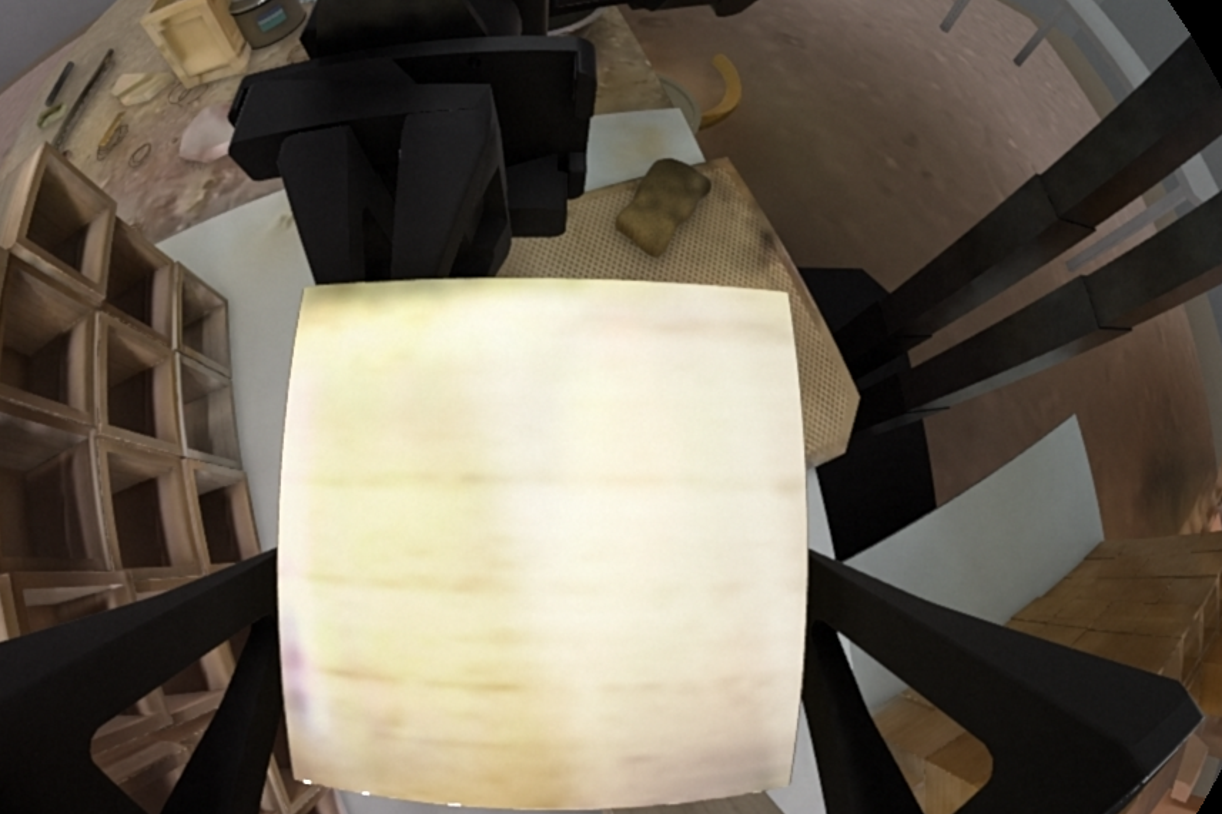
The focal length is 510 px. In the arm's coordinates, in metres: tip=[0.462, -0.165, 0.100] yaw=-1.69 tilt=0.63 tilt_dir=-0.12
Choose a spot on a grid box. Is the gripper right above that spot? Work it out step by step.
Grid box: at (43, 518)
Going straight down, the gripper lands at: (547, 563)
Offset right in the image ≈ -0.319 m
Offset up in the image ≈ -0.007 m (measured parallel to the ground, though from here the point appears above the landing spot)
Image right, in the arm's axes = (cos(yaw), sin(yaw)) = (cos(-1.69), sin(-1.69)) = (-0.119, -0.993)
Image up, in the arm's axes = (-sin(yaw), cos(yaw)) = (0.993, -0.119)
Move = offset right * image right + offset up * image up = -0.319 * (-0.119, -0.993) + (-0.007) * (0.993, -0.119) = (0.031, 0.318) m
New position = tip + move = (0.462, -0.165) + (0.031, 0.318) = (0.493, 0.153) m
Length of the move = sqrt(0.031^2 + 0.318^2) = 0.320 m
Lined up (within 0.02 m)? 0.320 >= 0.02, so no
